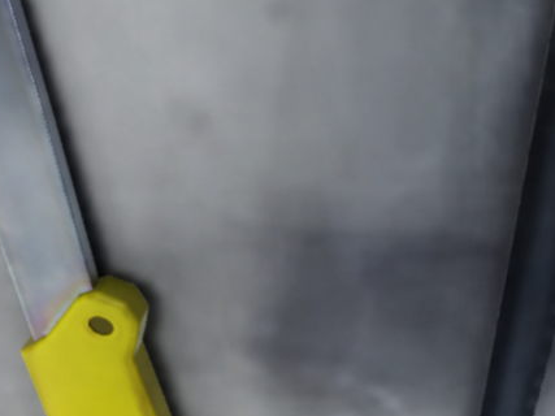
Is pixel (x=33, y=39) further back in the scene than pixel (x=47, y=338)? No
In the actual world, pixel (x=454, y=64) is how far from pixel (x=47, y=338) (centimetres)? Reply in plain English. ~9.8 cm
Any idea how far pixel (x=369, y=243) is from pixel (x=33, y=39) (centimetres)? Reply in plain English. 6.8 cm
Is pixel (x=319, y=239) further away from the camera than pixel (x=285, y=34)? Yes
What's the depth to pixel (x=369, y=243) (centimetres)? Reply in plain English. About 10.5 cm from the camera.
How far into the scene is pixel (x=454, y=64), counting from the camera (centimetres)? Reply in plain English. About 8.2 cm.
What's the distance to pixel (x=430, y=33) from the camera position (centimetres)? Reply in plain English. Estimated at 8.0 cm.
